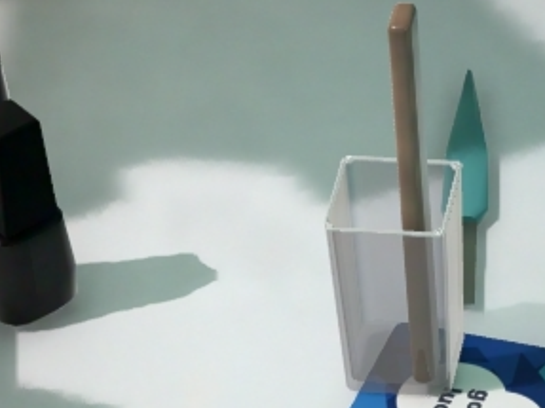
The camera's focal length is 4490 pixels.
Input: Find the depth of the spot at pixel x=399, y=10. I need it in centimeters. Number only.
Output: 126
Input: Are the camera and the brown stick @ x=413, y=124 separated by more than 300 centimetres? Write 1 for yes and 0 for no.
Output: 0
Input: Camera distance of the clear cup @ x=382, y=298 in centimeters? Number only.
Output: 131
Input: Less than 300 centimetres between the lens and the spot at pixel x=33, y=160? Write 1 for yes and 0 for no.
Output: 1
